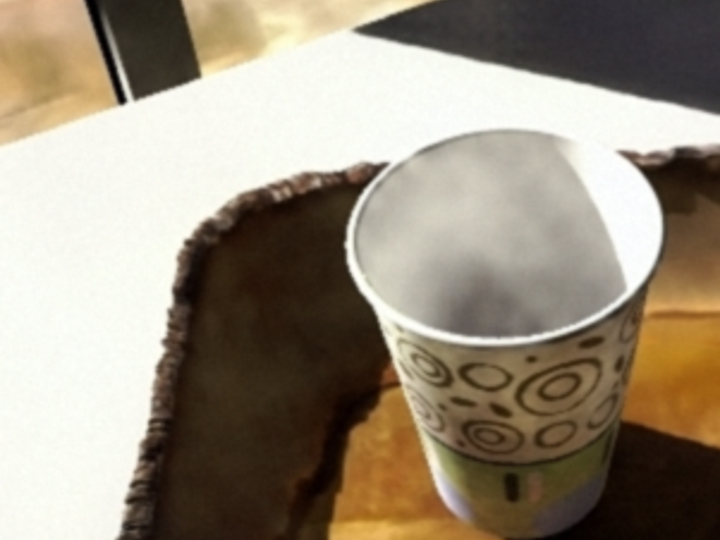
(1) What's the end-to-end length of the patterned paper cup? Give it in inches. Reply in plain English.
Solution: Maybe 4.9 inches.
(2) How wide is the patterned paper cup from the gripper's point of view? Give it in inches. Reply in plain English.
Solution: 3.2 inches, roughly.
